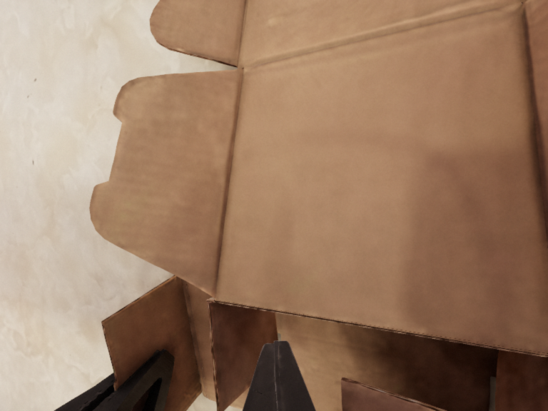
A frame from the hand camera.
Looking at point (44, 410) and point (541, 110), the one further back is point (44, 410).
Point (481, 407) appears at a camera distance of 13.0 cm.
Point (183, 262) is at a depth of 10.6 cm.
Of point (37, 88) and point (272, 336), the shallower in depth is point (272, 336).
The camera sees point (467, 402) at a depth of 13.3 cm.
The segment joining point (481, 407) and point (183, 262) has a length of 14.9 cm.
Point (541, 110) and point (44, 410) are 48.3 cm apart.
